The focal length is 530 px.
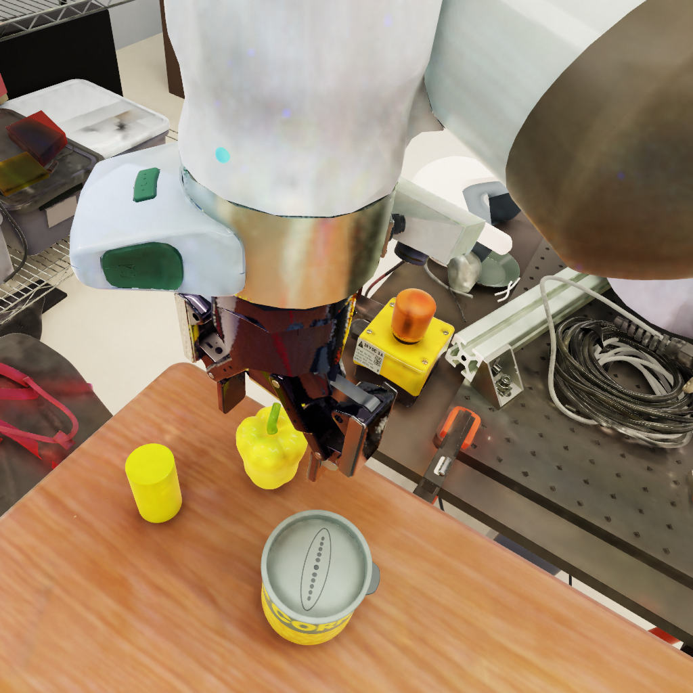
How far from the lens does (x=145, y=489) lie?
0.333 meters

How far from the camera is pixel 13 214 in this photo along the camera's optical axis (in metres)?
1.274

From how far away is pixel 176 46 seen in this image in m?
0.162

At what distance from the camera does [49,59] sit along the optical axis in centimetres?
164.9

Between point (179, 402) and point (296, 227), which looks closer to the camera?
point (296, 227)

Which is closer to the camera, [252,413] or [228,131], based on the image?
[228,131]

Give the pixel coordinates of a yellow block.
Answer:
(147,484)

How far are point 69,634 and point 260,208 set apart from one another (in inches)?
11.60

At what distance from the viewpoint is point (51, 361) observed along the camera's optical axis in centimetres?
109.7

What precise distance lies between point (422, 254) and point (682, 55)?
0.590 feet

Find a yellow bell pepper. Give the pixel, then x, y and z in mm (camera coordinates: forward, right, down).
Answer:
(271,451), at (358, -50, 71)

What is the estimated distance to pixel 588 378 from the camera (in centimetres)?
52.4

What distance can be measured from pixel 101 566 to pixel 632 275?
0.351 metres

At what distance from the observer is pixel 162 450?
0.345m

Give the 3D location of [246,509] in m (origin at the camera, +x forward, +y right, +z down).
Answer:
(0.388, -0.073, 0.118)

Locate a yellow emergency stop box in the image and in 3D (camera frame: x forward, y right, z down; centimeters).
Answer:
(405, 354), at (49.5, 5.4, 0.7)

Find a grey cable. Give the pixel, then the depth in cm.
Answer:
[553,277], 57.0 cm

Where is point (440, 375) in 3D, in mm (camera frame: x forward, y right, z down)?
(562, 99, 30)

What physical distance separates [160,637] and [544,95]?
0.350 m

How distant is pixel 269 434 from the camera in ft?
1.195

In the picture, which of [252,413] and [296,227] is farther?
[252,413]

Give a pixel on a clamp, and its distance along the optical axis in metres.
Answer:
[444, 457], 0.442 metres
